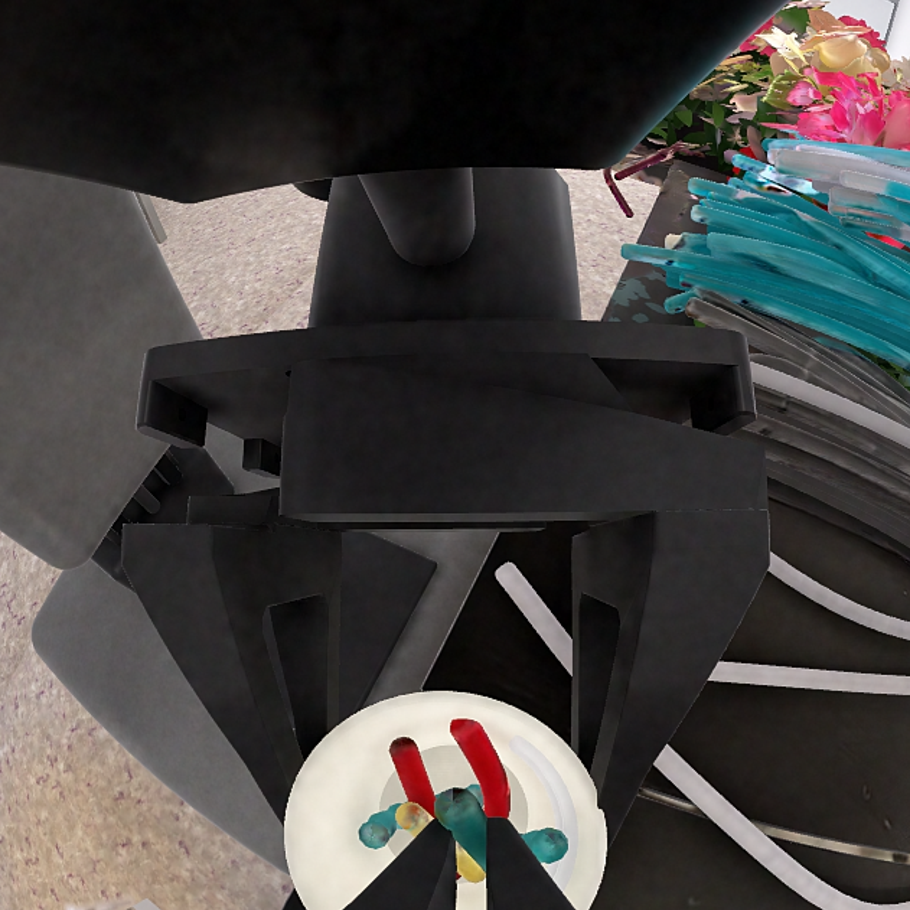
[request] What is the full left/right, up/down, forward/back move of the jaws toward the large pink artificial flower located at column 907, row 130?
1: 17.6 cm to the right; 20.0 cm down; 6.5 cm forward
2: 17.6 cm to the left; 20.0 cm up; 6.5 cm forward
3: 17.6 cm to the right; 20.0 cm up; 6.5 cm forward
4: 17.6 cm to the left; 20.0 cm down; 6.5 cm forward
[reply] 3: 17.6 cm to the right; 20.0 cm up; 6.5 cm forward
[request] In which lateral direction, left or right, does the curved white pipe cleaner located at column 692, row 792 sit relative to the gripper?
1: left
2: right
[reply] 2: right
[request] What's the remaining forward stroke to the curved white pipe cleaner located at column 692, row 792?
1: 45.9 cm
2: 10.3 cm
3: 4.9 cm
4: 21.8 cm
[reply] 3: 4.9 cm
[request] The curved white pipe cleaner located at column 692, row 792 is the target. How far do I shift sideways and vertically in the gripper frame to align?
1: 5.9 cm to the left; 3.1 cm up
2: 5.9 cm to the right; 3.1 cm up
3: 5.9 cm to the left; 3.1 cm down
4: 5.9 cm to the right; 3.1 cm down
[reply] 4: 5.9 cm to the right; 3.1 cm down
